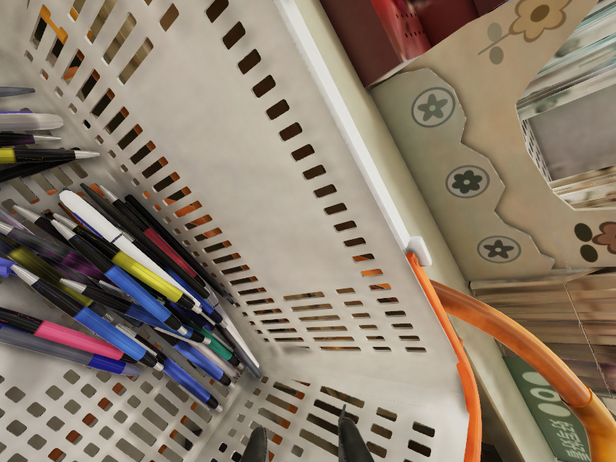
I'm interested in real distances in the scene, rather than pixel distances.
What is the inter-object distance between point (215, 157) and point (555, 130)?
0.377m

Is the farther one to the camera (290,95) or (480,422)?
(480,422)

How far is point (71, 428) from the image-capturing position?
0.228 meters

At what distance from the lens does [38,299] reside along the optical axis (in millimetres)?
223

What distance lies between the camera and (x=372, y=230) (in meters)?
0.197

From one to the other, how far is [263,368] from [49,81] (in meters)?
0.343

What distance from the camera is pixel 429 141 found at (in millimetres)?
294

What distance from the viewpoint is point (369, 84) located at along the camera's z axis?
28.9cm

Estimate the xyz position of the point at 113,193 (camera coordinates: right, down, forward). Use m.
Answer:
(-0.182, -0.036, 0.268)

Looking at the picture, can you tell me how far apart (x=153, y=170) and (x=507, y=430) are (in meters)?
0.902

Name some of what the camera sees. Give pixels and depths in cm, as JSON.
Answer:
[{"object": "white basket", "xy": [218, 165], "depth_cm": 21.4}, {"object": "orange cart", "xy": [610, 455], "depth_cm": 26.8}]

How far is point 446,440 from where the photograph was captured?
23.3 centimetres

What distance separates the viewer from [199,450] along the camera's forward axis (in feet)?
0.966

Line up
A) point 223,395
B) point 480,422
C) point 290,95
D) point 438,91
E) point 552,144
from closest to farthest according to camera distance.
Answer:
1. point 290,95
2. point 480,422
3. point 438,91
4. point 552,144
5. point 223,395

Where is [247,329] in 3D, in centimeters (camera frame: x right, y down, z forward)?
(-7.2, 11.6, 34.7)

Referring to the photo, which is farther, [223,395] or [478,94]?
[223,395]

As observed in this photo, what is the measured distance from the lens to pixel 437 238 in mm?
332

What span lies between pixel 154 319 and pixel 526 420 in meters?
0.471
